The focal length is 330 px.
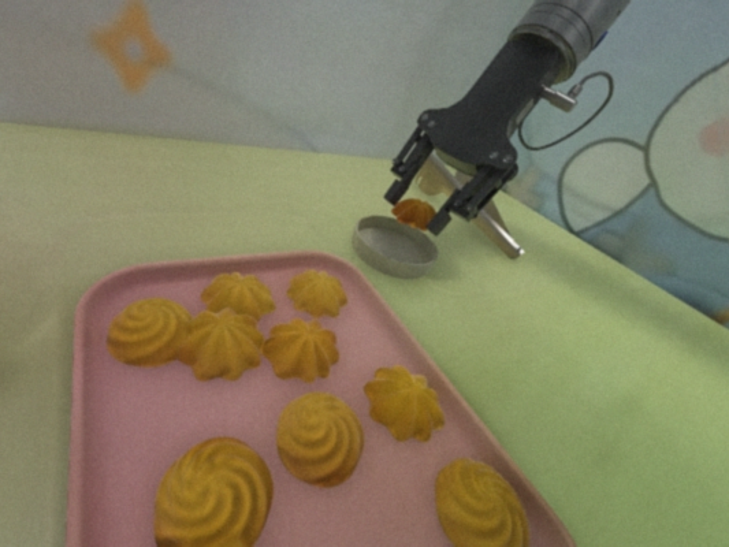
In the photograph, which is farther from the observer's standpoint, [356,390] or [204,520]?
[356,390]

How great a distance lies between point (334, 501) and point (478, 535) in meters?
0.058

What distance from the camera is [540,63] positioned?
0.244 m

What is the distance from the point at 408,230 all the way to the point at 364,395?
198 mm

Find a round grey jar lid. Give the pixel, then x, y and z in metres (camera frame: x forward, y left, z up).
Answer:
[398, 245], at (0.320, -0.033, 0.027)

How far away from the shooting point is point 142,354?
5.70 inches

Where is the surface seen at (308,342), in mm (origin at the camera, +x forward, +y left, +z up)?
(172, 30, -37)

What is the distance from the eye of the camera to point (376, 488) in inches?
5.59

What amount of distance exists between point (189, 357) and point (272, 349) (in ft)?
0.132

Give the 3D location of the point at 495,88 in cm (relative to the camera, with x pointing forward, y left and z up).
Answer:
(25.5, -9.9, 14.1)

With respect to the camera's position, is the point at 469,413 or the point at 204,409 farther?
the point at 469,413

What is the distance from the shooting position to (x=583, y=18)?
0.233 metres

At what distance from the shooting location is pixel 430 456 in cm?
16.2

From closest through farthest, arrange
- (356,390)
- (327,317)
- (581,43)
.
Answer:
(356,390) < (327,317) < (581,43)

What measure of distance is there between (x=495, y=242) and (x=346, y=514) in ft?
1.096

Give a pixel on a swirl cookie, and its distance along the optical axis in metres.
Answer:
(216, 510), 0.107 metres

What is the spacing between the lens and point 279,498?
0.417 ft

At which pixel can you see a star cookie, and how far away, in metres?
(415, 214), 0.273 metres

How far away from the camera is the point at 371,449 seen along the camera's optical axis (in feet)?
0.508

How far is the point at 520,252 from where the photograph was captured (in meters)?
0.373
